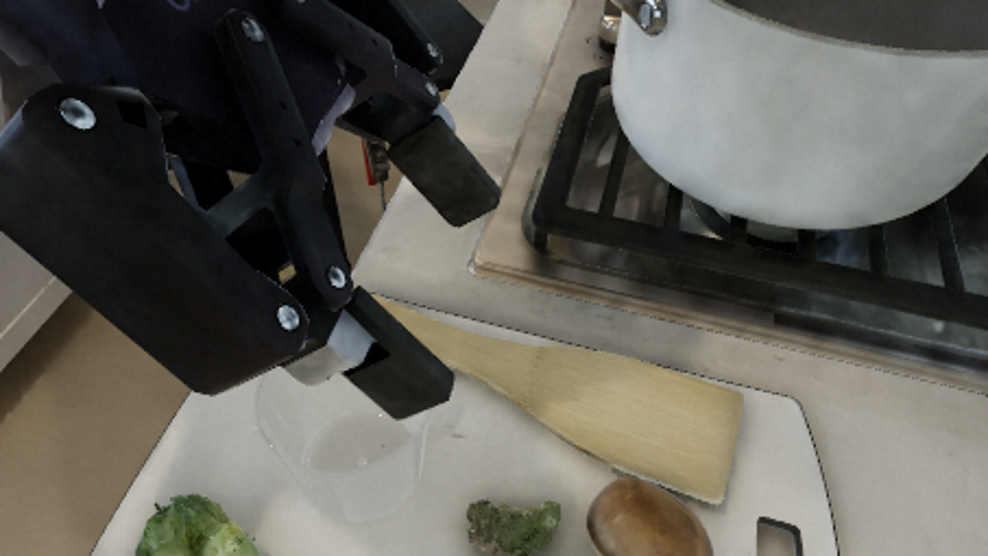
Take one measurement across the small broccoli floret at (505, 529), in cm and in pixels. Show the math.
Real span: about 3.3 cm
Edge pixels: (469, 528), (549, 531)
Span in pixels = sqrt((549 - 469)^2 + (531 - 528)^2) = 80 px
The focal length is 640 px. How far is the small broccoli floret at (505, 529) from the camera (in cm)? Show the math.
Distance from the camera = focal length * real span / span in pixels = 640 * 3.3 / 80 = 26.4 cm
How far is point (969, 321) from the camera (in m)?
0.305
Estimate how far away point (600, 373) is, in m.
0.319
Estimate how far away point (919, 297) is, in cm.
31.3
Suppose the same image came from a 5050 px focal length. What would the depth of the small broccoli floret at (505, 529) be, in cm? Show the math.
Distance from the camera = focal length * real span / span in pixels = 5050 * 3.3 / 80 = 208.3 cm
